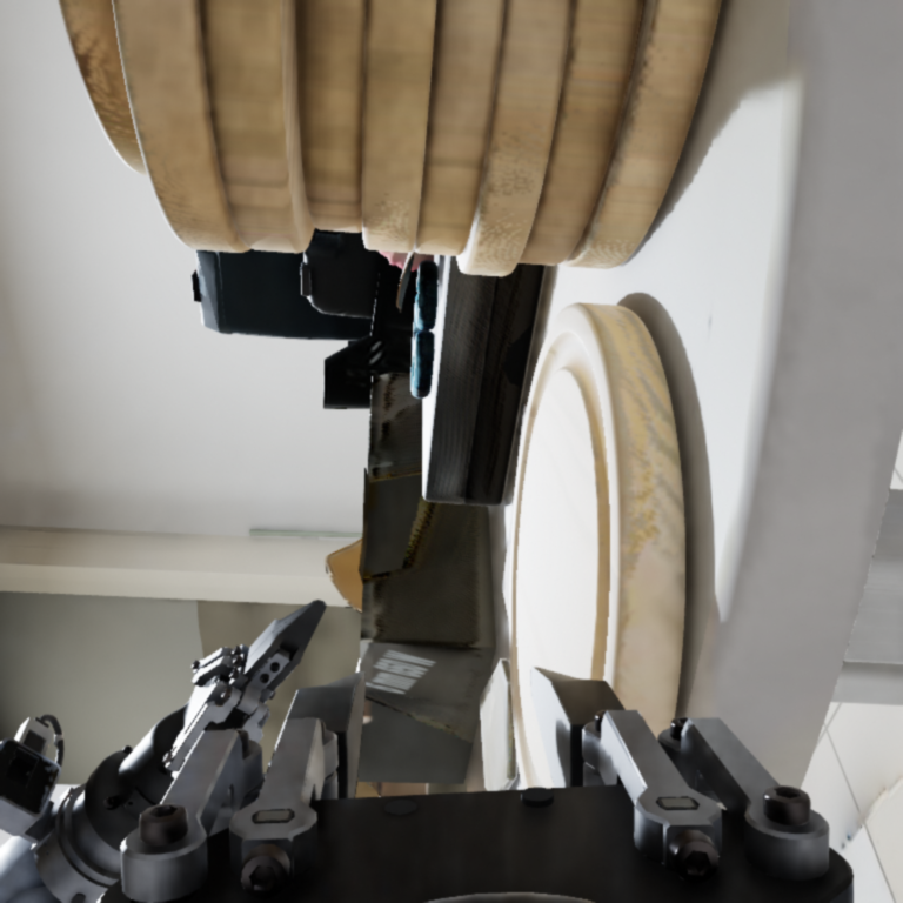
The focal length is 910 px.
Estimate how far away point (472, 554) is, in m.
0.676
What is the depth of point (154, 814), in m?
0.111
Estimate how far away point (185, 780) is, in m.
0.127
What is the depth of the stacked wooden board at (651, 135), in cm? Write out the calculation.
Actual span ≈ 2.0 cm
Endpoints: (618, 125), (682, 145)
Span in pixels = √((682 − 618)² + (145 − 125)²) = 67 px
Distance from the camera = focal length × actual span ÷ span in pixels = 910 × 2.0 ÷ 67 = 27.2 cm
